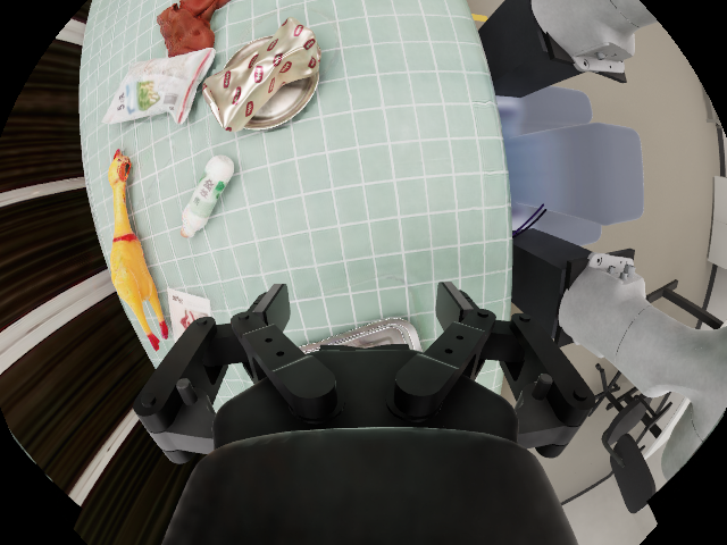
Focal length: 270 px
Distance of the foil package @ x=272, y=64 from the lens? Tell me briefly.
About 20.8 cm.
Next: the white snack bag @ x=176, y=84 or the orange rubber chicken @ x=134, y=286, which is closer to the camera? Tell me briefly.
It's the white snack bag.
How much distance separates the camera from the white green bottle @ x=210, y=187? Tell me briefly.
It's about 28.4 cm away.
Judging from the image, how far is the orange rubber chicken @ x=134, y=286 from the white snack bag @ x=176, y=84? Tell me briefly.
Just about 29.3 cm.
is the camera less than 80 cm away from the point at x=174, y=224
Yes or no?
yes
